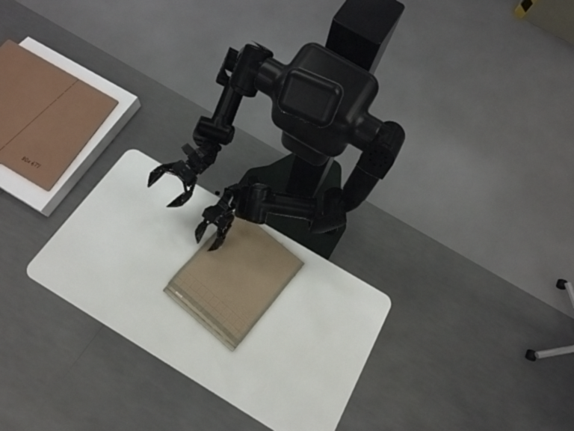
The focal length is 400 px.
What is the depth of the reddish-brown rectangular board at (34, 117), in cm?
246.4
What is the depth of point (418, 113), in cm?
279.7
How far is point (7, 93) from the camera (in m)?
2.371
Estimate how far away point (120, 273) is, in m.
1.435
